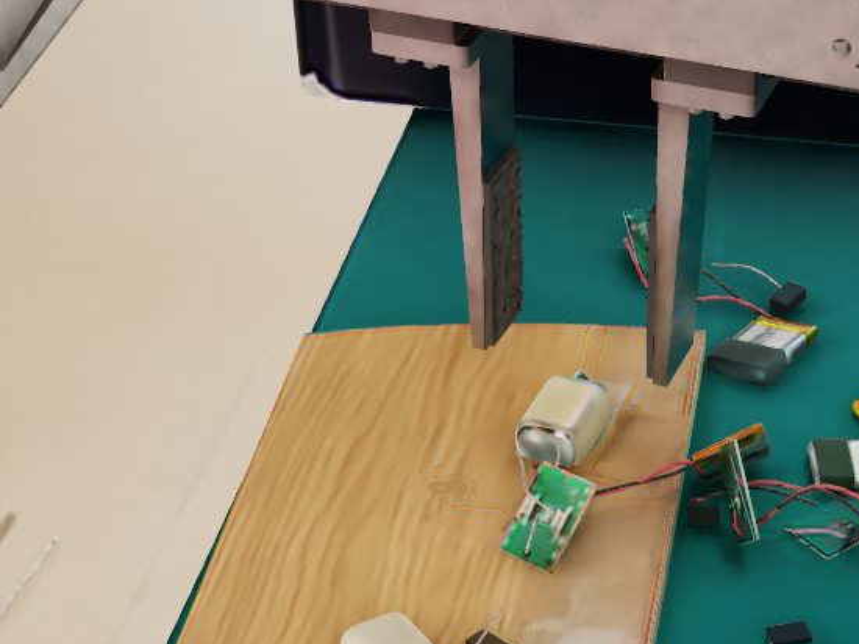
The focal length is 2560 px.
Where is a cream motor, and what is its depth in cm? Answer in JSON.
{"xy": [563, 416], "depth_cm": 70.7}
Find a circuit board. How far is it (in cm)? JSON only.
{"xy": [730, 450], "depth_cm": 68.3}
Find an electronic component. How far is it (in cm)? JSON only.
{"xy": [567, 499], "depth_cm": 67.3}
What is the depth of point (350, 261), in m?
0.818
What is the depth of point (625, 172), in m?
0.867
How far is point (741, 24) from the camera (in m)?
0.606
